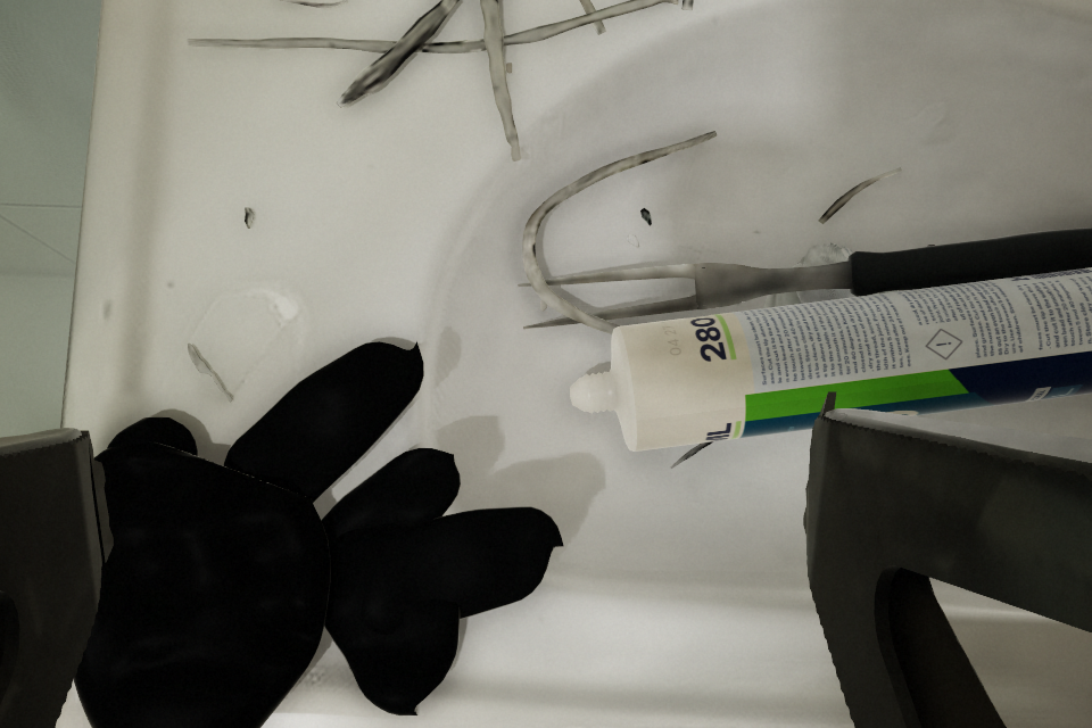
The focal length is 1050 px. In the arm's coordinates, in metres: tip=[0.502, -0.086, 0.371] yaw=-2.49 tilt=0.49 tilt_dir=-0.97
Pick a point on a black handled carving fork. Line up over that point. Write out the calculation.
Black handled carving fork: pixel (901, 264)
Spot straight below the gripper: (474, 487)
Offset right in the picture: about 0.164 m
Offset up in the picture: about 0.086 m
Picture right, in the arm's axes = (cos(yaw), sin(yaw)) = (cos(-2.49), sin(-2.49)) = (-0.795, -0.606)
Picture up, in the arm's axes = (-sin(yaw), cos(yaw)) = (0.606, -0.795)
Move = offset right * picture right + offset up * picture up = 0.164 * (-0.795, -0.606) + 0.086 * (0.606, -0.795) = (-0.078, -0.168) m
Goal = tip + move = (0.502, -0.086) + (-0.078, -0.168) = (0.424, -0.254) m
Length of the move = sqrt((-0.078)^2 + (-0.168)^2) = 0.185 m
Lined up to begin with (within 0.02 m)? 0.185 >= 0.02, so no
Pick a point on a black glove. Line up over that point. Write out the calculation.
Black glove: pixel (236, 607)
Spot straight below the gripper: (474, 487)
Offset right in the picture: about -0.071 m
Offset up in the picture: about -0.036 m
Picture right, in the arm's axes = (cos(yaw), sin(yaw)) = (cos(-2.49), sin(-2.49)) = (-0.795, -0.606)
Picture up, in the arm's axes = (-sin(yaw), cos(yaw)) = (0.606, -0.795)
Move = offset right * picture right + offset up * picture up = -0.071 * (-0.795, -0.606) + (-0.036) * (0.606, -0.795) = (0.035, 0.072) m
Goal = tip + move = (0.502, -0.086) + (0.035, 0.072) = (0.537, -0.014) m
Length of the move = sqrt(0.035^2 + 0.072^2) = 0.080 m
Lined up to begin with (within 0.02 m)? 0.080 >= 0.02, so no
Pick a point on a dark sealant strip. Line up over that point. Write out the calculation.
Dark sealant strip: pixel (408, 41)
Spot straight below the gripper: (474, 487)
Offset right in the picture: about -0.023 m
Offset up in the picture: about 0.151 m
Picture right, in the arm's axes = (cos(yaw), sin(yaw)) = (cos(-2.49), sin(-2.49)) = (-0.795, -0.606)
Picture up, in the arm's axes = (-sin(yaw), cos(yaw)) = (0.606, -0.795)
Move = offset right * picture right + offset up * picture up = -0.023 * (-0.795, -0.606) + 0.151 * (0.606, -0.795) = (0.110, -0.106) m
Goal = tip + move = (0.502, -0.086) + (0.110, -0.106) = (0.612, -0.192) m
Length of the move = sqrt(0.110^2 + (-0.106)^2) = 0.153 m
Lined up to begin with (within 0.02 m)? 0.153 >= 0.02, so no
